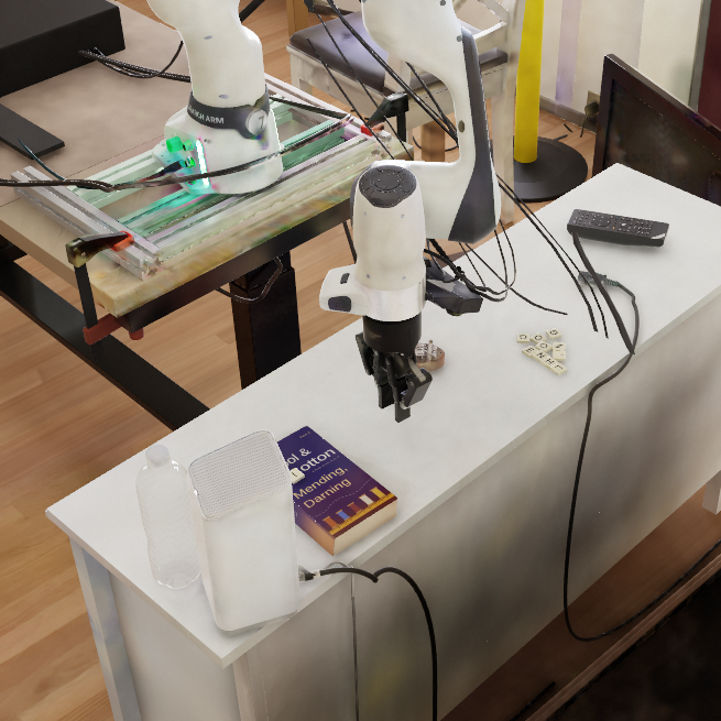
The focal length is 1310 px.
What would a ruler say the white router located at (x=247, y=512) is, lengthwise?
0.22 m
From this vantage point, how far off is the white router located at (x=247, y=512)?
1.41 m
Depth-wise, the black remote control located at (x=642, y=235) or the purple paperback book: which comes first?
The purple paperback book
